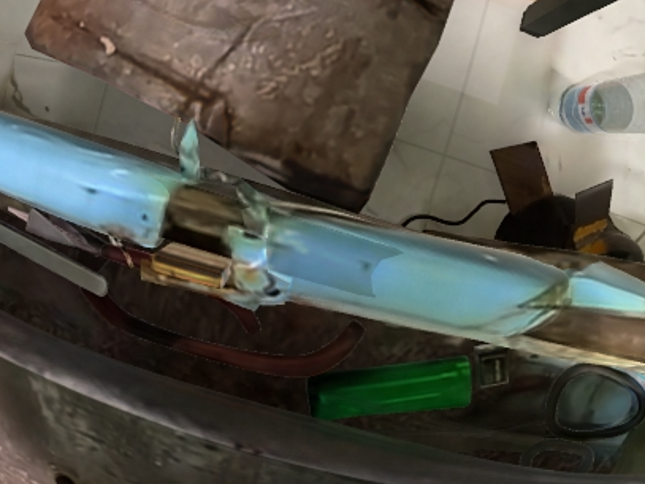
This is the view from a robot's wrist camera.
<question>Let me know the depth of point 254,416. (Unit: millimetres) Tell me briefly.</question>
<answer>Estimated at 132 millimetres.</answer>
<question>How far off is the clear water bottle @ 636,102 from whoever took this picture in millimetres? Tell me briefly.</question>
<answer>Close to 511 millimetres.</answer>
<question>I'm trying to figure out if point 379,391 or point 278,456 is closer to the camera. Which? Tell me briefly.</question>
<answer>Point 278,456.</answer>
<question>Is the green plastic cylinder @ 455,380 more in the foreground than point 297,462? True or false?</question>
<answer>False.</answer>
